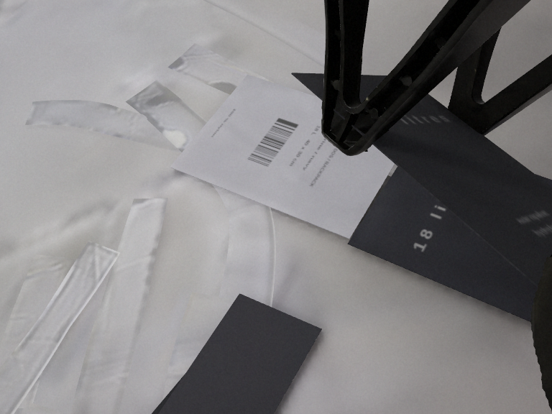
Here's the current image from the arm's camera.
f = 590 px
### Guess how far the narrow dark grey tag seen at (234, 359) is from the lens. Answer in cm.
Approximately 23.2cm.

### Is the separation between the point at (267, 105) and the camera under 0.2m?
No.

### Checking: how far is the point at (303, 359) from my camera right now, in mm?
I'd estimate 231mm.

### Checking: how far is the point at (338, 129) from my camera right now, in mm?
I'd say 177mm.

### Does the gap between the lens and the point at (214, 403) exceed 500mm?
No.

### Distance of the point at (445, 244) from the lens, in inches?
10.2in.

